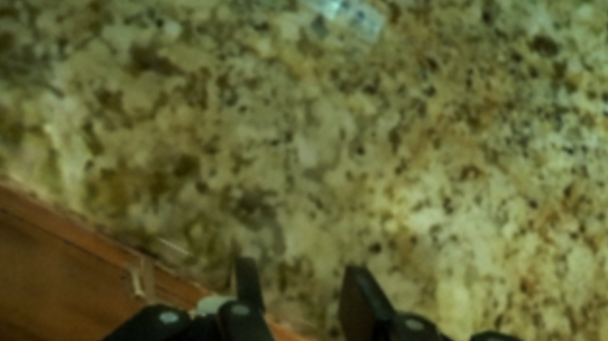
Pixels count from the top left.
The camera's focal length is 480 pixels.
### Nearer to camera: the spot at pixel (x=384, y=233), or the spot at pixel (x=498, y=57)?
the spot at pixel (x=384, y=233)

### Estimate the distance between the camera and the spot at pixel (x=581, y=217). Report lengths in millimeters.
approximately 262mm

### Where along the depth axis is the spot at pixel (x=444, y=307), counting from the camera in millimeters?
approximately 222mm

